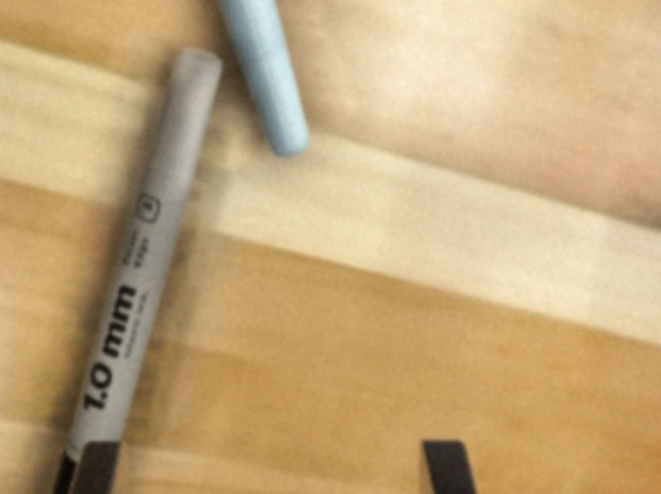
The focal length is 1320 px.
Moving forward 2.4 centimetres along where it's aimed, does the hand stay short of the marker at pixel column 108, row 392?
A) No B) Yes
B) Yes
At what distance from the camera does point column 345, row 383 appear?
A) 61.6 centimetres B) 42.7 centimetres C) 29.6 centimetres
C) 29.6 centimetres
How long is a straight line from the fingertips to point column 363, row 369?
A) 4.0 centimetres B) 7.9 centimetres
B) 7.9 centimetres
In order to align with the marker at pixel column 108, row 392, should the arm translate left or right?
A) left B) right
A) left
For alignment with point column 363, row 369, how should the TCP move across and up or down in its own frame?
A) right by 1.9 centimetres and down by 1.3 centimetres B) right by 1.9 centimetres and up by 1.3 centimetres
A) right by 1.9 centimetres and down by 1.3 centimetres
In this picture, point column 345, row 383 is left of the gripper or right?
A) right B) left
A) right
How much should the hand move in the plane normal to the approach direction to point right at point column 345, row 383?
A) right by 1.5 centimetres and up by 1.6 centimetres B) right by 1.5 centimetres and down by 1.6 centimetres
B) right by 1.5 centimetres and down by 1.6 centimetres
